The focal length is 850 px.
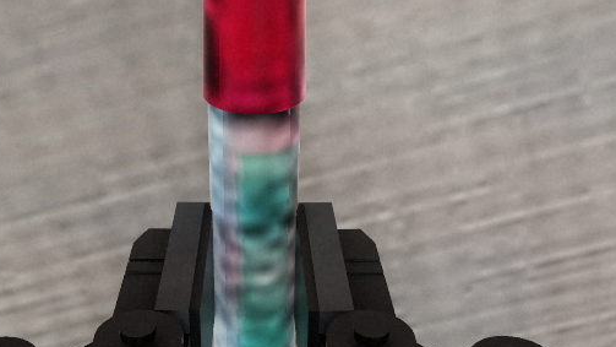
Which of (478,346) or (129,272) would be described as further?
(129,272)

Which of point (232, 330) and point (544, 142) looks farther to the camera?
point (544, 142)

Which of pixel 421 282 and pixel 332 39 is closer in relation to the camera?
pixel 332 39

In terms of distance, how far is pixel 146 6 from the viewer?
0.21 m

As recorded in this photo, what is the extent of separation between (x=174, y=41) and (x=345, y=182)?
5.9 centimetres

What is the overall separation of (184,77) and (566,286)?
0.12 m

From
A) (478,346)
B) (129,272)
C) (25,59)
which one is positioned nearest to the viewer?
(478,346)

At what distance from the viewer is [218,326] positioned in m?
0.16

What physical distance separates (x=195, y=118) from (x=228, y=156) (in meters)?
0.08

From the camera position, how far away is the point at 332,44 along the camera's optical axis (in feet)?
0.70

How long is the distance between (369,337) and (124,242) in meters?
0.14

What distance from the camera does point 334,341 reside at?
11.4 cm

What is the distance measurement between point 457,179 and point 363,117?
0.104 ft

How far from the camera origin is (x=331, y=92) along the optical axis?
0.22 meters

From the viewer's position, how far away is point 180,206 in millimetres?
150

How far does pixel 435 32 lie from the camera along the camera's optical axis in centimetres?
21.2

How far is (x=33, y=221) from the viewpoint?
9.09 inches

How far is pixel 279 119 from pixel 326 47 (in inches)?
3.12

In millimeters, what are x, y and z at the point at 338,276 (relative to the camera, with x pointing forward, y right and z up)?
(131, 5, -16)

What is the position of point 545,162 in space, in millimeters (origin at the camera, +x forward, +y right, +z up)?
(229, 63, 3)

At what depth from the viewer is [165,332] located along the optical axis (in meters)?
0.12

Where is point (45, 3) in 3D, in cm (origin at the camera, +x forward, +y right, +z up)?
(20.5, -6.4, 4.2)

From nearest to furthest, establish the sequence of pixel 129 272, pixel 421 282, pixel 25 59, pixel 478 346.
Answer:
1. pixel 478 346
2. pixel 129 272
3. pixel 25 59
4. pixel 421 282
